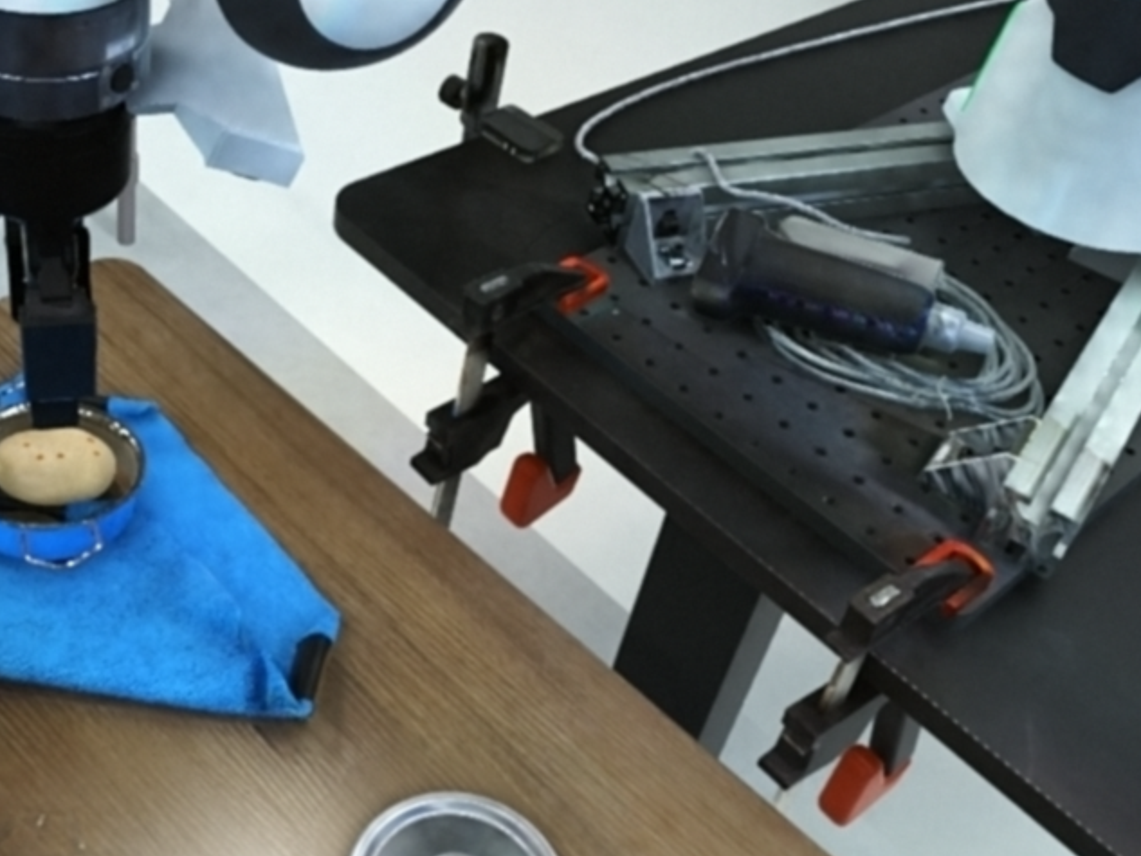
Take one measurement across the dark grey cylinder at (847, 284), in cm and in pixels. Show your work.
Actual size ≈ 6.0 cm
Endpoints: (837, 338), (857, 234)
Size in pixels = √((857 - 837)² + (338 - 234)²) = 106 px
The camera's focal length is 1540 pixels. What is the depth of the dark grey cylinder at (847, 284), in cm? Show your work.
Depth = focal length · actual size / size in pixels = 1540 · 6.0 / 106 = 87.2 cm
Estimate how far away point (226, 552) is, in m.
0.795
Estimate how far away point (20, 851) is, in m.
0.663
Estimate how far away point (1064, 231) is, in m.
0.875
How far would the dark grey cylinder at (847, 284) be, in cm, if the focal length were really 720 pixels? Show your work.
Depth = focal length · actual size / size in pixels = 720 · 6.0 / 106 = 40.8 cm
